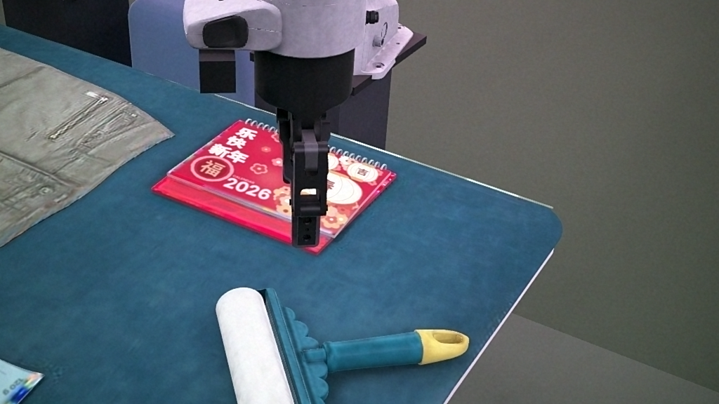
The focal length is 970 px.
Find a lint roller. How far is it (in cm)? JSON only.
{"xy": [260, 318], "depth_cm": 85.0}
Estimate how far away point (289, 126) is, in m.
0.740
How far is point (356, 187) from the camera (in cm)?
108.6
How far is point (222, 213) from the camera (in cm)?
103.7
